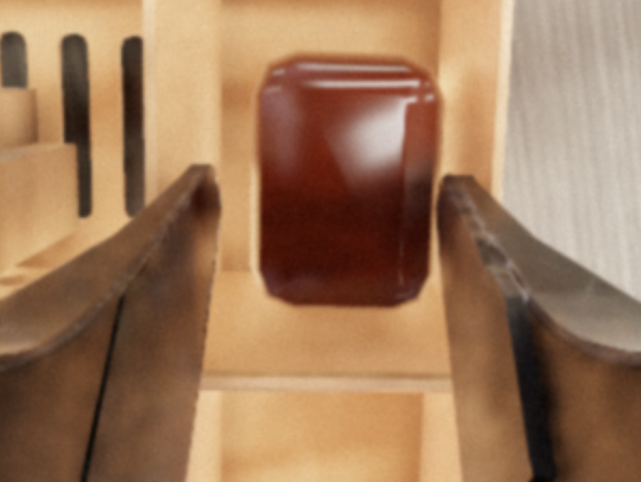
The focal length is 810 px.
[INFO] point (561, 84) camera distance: 226mm
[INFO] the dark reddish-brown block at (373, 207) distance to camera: 154mm
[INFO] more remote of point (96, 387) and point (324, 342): point (324, 342)
